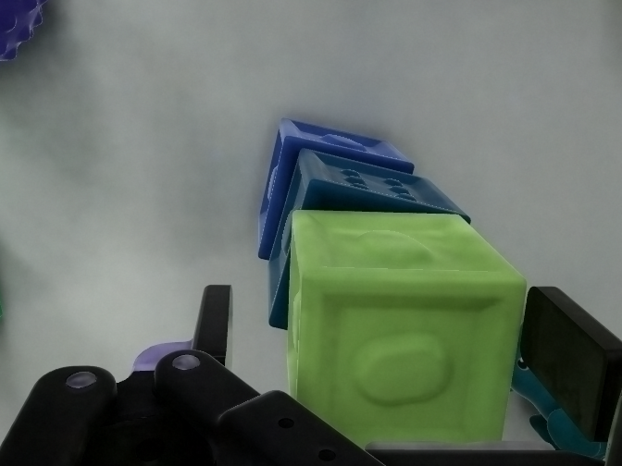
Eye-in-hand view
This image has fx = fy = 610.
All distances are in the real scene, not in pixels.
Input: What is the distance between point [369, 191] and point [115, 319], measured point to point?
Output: Just about 183 millimeters.
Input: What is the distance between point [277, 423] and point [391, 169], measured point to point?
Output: Just about 169 millimeters.
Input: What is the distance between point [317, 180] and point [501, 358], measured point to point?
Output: Just about 75 millimeters.
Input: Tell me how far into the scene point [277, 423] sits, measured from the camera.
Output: It's 91 millimeters away.
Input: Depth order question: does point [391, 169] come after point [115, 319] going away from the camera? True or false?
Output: false
